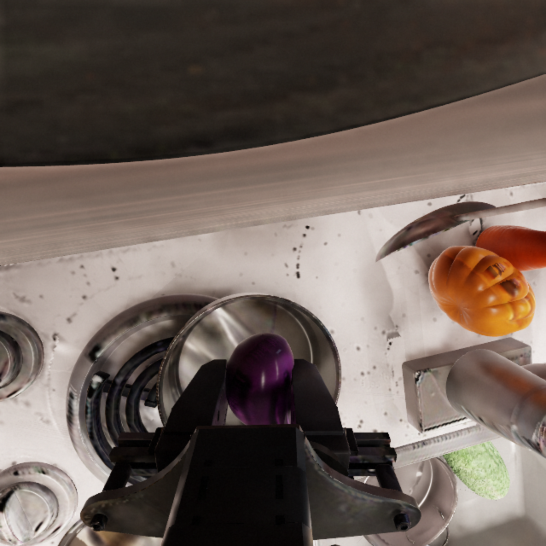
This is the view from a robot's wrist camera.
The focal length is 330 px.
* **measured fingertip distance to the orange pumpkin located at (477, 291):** 125 millimetres
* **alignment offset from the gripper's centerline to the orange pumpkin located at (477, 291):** 117 millimetres right, then 32 millimetres up
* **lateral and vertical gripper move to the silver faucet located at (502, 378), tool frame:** 138 millimetres right, then 19 millimetres down
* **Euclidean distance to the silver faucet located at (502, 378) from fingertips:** 141 millimetres
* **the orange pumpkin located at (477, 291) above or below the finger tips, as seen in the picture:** above
